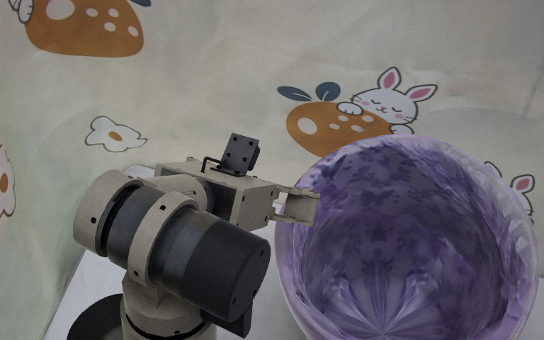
Estimate the camera's range to the surface at (377, 234).
(A) 1812 mm
(B) 3162 mm
(C) 1039 mm
=> C
Depth reading at the surface at (408, 154)?
(A) 638 mm
(B) 1282 mm
(C) 904 mm
(D) 450 mm
=> C
Report the depth value at the surface at (206, 172).
(A) 1520 mm
(B) 698 mm
=> B
